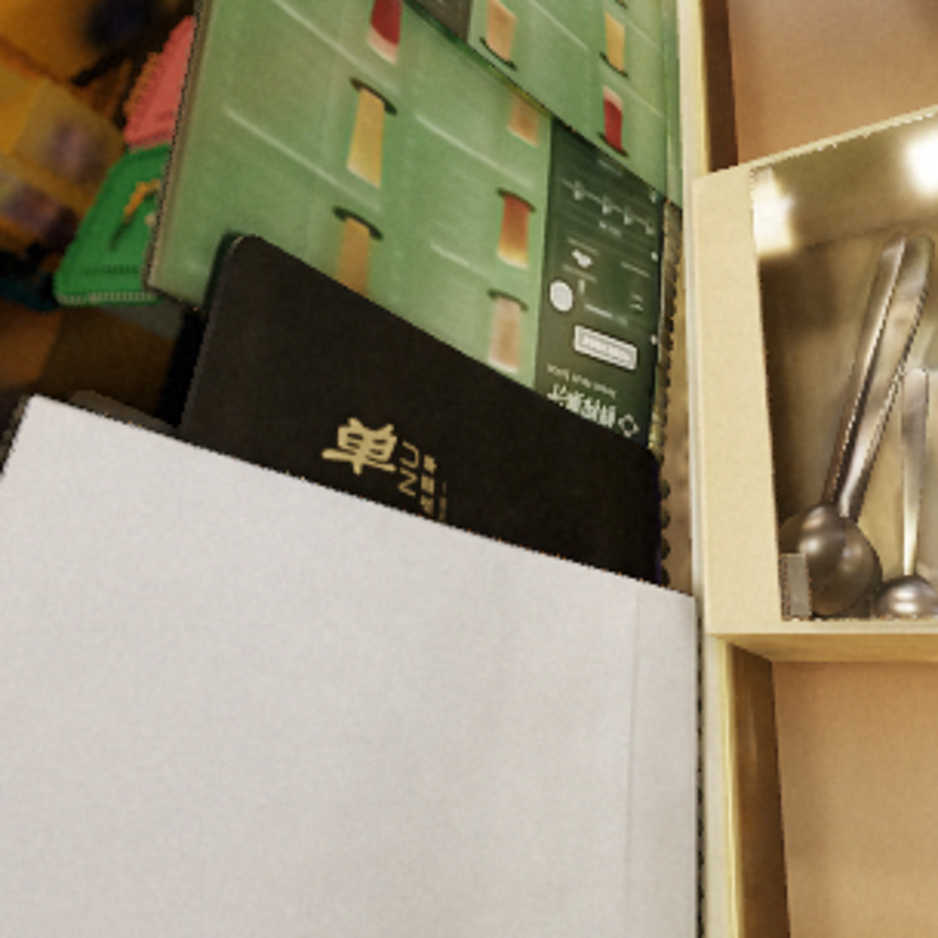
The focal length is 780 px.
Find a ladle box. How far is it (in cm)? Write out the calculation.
Location: (847, 349)
Edges: (892, 117), (908, 660)
Size in pixels = √((908 − 892)² + (660 − 117)²) = 543 px
Real size ≈ 37.7 cm
Depth = focal length × real size ÷ size in pixels = 780 × 37.7 ÷ 543 = 54.2 cm
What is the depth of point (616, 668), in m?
0.48
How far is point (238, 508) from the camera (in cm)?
34.7
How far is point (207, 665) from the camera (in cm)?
31.8
